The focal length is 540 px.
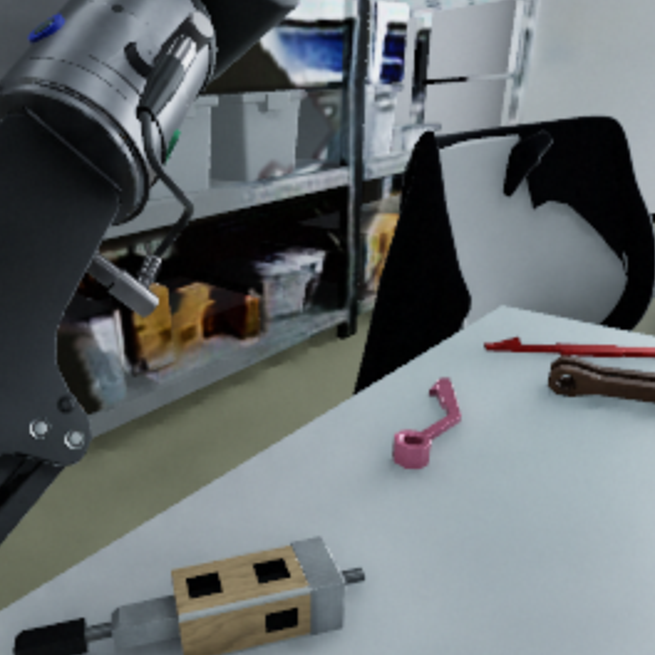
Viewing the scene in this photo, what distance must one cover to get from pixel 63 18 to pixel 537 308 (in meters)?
0.955

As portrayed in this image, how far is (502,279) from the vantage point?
939 mm

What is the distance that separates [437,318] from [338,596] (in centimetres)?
64.0

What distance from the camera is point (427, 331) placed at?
85.0 centimetres

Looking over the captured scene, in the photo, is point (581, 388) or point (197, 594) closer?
point (197, 594)

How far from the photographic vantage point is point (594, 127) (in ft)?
3.436

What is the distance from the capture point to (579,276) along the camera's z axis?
1042 mm

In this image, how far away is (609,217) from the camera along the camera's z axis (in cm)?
105.6

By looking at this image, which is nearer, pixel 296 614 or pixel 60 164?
pixel 60 164

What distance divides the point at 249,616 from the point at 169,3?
236mm

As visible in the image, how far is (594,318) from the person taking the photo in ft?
3.652

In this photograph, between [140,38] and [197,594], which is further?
[197,594]

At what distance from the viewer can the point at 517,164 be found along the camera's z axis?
0.970m

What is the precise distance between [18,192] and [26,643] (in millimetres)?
181

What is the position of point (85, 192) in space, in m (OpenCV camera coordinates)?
(-0.076, -0.042, 0.158)

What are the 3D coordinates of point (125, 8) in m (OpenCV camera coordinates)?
(-0.067, -0.105, 0.171)

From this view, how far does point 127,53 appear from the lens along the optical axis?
16.4cm
